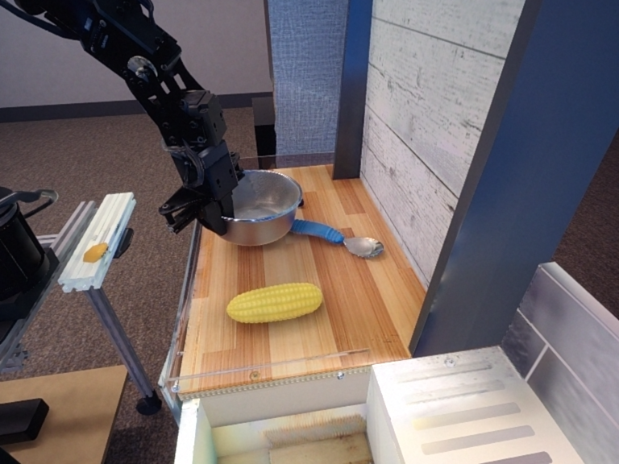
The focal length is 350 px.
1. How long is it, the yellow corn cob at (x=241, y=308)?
0.09 m
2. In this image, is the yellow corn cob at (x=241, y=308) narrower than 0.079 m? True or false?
true
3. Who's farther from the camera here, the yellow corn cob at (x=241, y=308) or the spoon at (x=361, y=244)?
the spoon
